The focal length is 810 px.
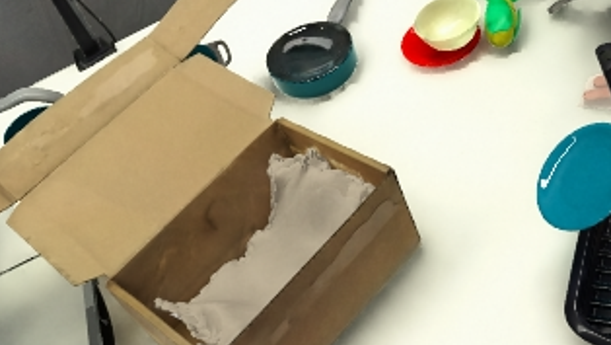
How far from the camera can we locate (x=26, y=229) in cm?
81.5

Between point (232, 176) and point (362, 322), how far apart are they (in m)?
0.193

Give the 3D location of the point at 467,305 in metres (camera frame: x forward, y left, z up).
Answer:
(0.739, -0.151, -0.122)

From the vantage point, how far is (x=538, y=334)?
27.46 inches

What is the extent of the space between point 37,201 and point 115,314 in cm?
14.4

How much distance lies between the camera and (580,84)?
0.868 meters

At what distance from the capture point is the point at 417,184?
2.793 feet

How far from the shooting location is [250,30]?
1127 millimetres

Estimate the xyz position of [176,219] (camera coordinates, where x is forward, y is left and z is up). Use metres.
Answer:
(0.778, 0.122, -0.044)

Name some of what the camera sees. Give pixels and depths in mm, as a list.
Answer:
- toy corn [501, 36]: 917 mm
- teal plate [576, 190]: 669 mm
- brown cardboard box [102, 193]: 818 mm

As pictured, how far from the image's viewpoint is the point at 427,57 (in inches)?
38.19

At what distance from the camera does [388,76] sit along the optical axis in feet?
3.199

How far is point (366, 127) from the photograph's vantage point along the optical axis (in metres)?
0.930
